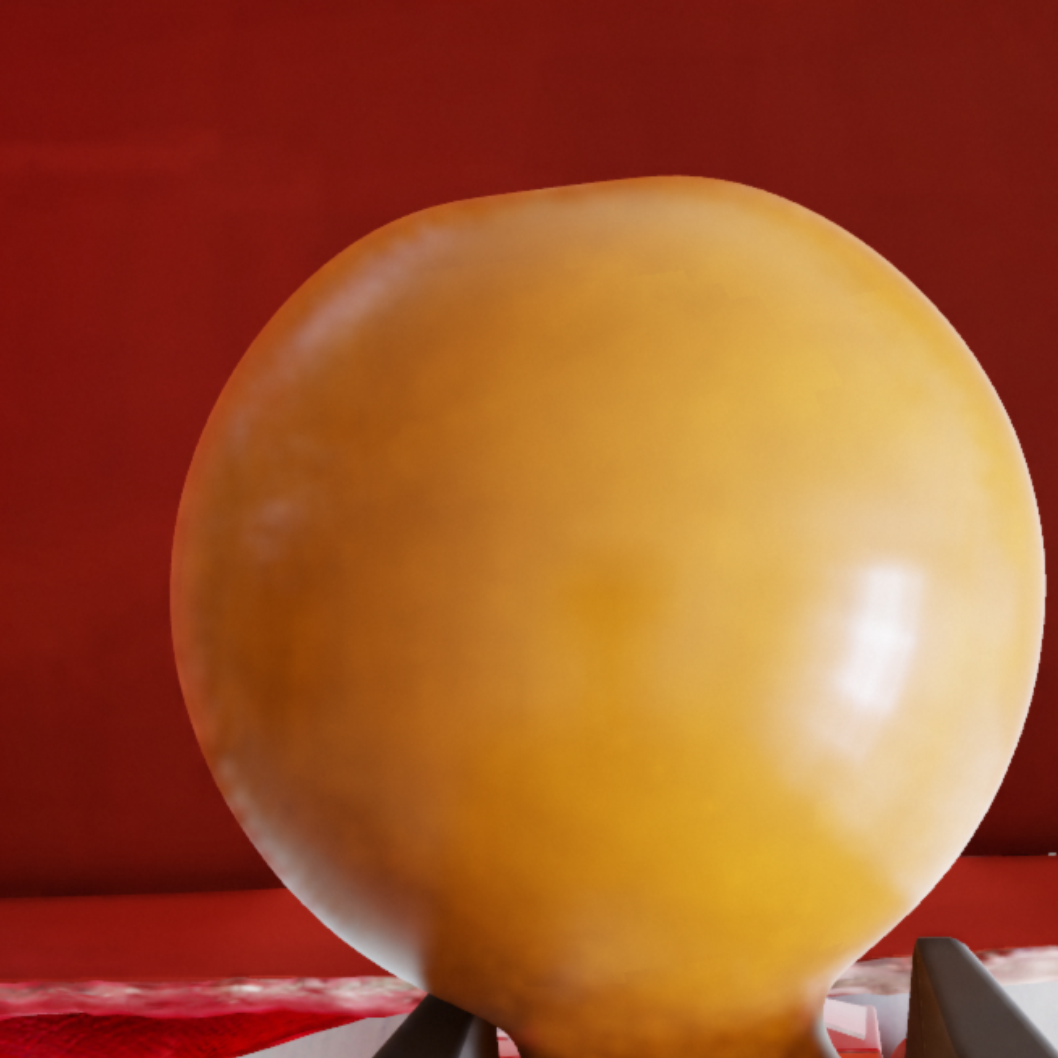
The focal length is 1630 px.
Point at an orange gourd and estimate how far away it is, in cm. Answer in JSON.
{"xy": [756, 557], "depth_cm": 7.7}
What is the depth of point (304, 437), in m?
0.081
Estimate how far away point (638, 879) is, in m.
0.080
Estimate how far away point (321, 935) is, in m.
0.216
